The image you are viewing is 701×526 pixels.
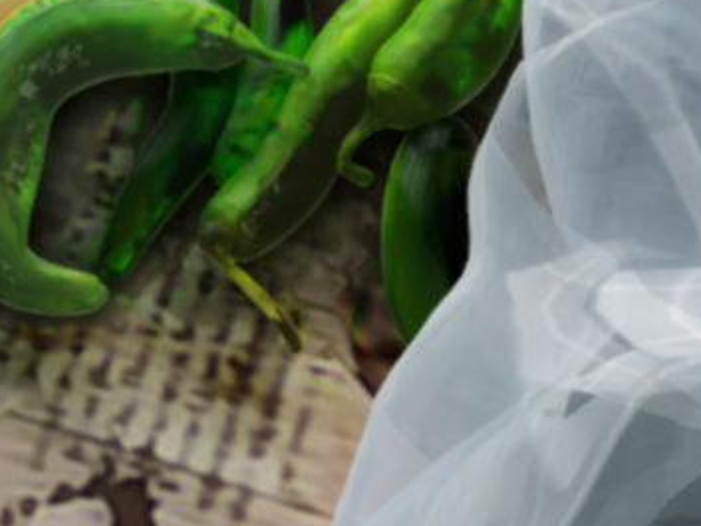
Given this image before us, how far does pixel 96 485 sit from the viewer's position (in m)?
0.61

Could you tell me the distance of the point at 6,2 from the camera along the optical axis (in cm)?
63.7

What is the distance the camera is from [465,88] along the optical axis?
0.62m

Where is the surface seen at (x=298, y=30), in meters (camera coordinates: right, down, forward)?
(-0.015, -0.066, 0.626)

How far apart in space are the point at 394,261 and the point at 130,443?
0.09 metres

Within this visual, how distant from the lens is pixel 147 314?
2.037 ft

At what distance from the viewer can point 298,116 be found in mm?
615

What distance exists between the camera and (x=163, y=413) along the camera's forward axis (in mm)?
615

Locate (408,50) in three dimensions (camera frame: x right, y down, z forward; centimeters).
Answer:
(1.6, -5.9, 61.3)

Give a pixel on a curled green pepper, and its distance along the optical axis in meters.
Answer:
(102, 26), 0.607 meters

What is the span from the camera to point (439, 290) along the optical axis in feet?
1.99

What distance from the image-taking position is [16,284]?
1.987ft
